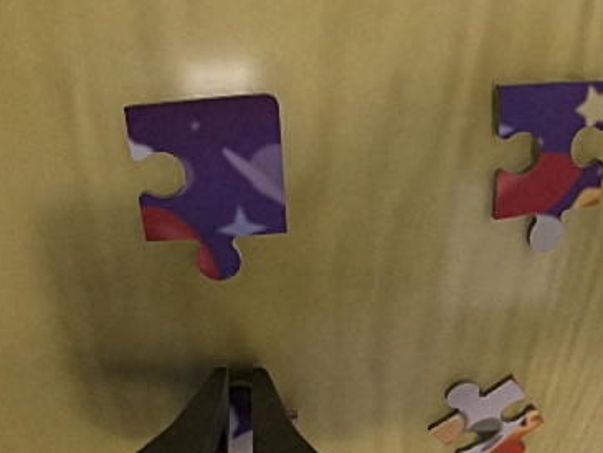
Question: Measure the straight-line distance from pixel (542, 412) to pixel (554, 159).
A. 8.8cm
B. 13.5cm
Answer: A.

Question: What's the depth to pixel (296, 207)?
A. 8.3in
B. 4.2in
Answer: B.

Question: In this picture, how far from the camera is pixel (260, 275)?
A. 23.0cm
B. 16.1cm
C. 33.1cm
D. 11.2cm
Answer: D.

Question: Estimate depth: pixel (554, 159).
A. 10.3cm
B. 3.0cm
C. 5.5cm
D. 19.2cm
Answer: A.

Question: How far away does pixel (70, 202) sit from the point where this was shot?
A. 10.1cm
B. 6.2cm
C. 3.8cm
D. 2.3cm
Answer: A.

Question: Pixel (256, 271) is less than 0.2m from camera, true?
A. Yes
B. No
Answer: A.

